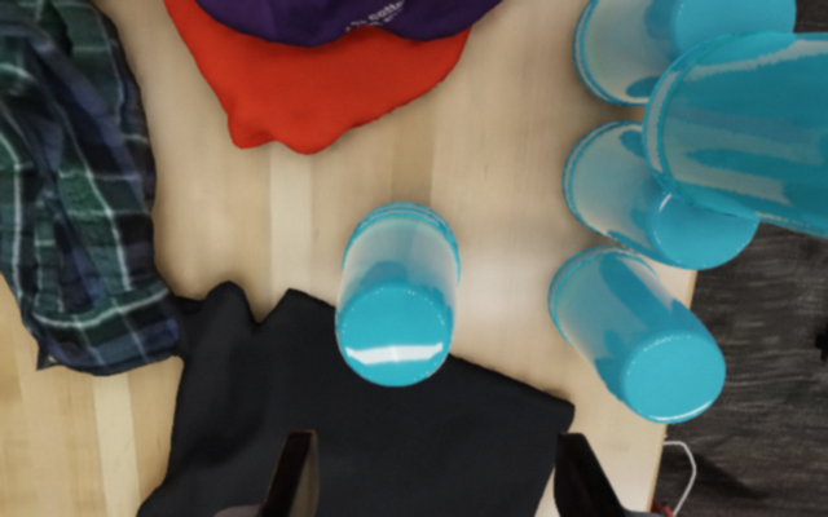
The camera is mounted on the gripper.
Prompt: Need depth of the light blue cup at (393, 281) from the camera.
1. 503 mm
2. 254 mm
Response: 2

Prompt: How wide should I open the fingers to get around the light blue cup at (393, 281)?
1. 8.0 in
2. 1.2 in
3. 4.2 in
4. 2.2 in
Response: 4

